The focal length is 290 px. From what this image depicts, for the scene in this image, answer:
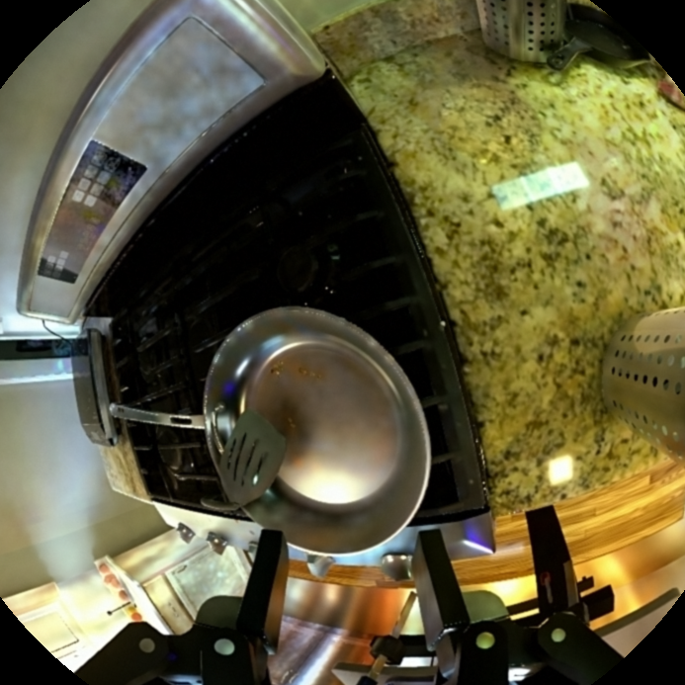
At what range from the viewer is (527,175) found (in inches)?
9.16

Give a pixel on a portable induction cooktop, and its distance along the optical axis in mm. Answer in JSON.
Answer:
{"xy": [95, 365], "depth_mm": 588}

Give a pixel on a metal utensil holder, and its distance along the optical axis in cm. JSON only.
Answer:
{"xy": [631, 349], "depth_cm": 15.8}

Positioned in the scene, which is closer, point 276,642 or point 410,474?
point 276,642

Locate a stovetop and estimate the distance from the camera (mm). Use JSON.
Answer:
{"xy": [358, 150], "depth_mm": 296}

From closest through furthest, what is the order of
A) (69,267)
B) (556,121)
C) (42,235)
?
(556,121)
(42,235)
(69,267)

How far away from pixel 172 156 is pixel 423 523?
0.498 m

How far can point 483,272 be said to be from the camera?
263 mm

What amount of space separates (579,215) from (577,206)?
0.45 inches

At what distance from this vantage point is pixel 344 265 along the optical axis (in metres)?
0.350

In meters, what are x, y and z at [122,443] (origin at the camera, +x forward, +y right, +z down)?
(0.634, -0.628, 0.288)

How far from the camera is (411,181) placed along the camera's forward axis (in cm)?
28.9

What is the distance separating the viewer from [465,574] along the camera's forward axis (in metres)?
1.072

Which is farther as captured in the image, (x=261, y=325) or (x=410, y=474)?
(x=261, y=325)

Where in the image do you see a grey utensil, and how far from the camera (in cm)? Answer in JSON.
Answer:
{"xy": [250, 426], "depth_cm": 31.0}

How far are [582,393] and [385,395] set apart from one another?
208 mm

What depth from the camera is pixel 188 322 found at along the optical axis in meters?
0.475

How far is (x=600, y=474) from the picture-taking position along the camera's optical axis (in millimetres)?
205

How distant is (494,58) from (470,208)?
0.846 feet

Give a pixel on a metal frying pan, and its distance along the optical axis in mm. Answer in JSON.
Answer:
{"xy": [330, 432], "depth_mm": 309}

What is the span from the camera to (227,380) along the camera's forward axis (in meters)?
0.338

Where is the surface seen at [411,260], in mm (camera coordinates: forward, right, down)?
(278, 69, -82)
